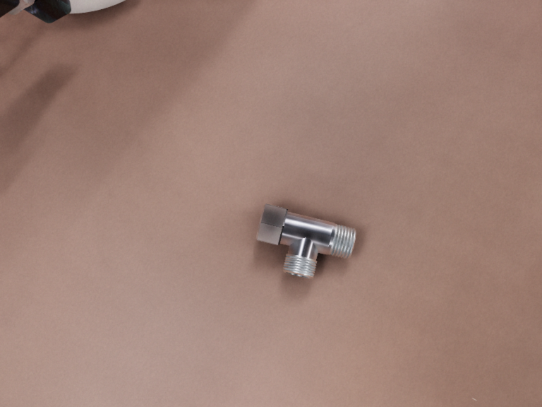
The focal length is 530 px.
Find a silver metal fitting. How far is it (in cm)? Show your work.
Position in the image: (317, 232)
Endpoints: (256, 232), (347, 258)
Size in the image = √((347 − 256)² + (258 − 232)²) = 95 px
Real size ≈ 5.8 cm
Depth = focal length × real size ÷ size in the image = 530 × 5.8 ÷ 95 = 32.4 cm
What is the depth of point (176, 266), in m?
0.33
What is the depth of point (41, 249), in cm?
34.0
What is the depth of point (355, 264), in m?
0.33
